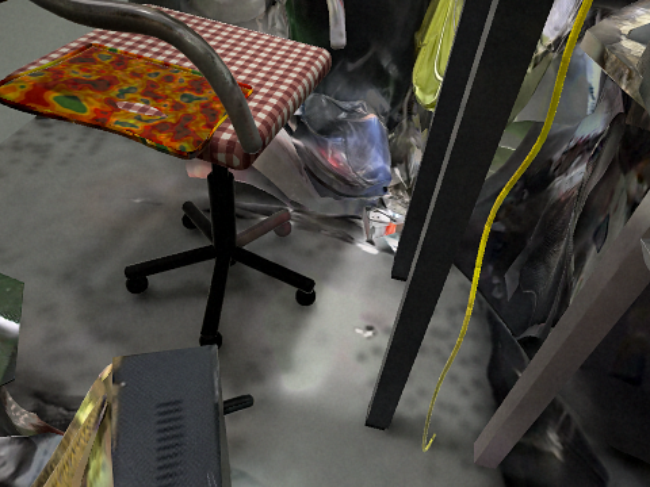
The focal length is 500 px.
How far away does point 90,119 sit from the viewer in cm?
63.9

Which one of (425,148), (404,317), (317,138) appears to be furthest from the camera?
(317,138)

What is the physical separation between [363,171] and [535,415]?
732 mm

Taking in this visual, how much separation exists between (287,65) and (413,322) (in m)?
0.448

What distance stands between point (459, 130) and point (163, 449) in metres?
0.404

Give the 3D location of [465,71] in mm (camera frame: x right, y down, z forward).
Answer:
(233, -286, 817)

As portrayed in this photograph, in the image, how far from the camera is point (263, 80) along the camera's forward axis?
756mm

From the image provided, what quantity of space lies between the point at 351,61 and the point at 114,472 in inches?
44.45

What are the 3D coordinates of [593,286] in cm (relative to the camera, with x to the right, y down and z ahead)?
(31.4, 5.0, 57.1)

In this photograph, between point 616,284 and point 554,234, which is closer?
point 616,284

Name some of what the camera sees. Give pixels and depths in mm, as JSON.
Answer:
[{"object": "chair", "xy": [294, 75], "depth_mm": 779}, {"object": "plastic bag", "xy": [355, 153], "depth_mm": 1297}, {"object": "mottled orange cloth", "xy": [87, 95], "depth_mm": 673}, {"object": "yellow cord", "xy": [551, 108], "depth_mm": 273}]

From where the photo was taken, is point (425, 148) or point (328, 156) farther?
point (328, 156)

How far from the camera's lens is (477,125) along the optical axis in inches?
18.54

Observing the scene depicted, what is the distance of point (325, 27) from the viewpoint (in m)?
1.254

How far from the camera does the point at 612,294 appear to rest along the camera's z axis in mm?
548

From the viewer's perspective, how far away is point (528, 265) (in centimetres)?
108.2

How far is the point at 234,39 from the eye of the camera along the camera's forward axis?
848 millimetres

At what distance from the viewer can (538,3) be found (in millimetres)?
390
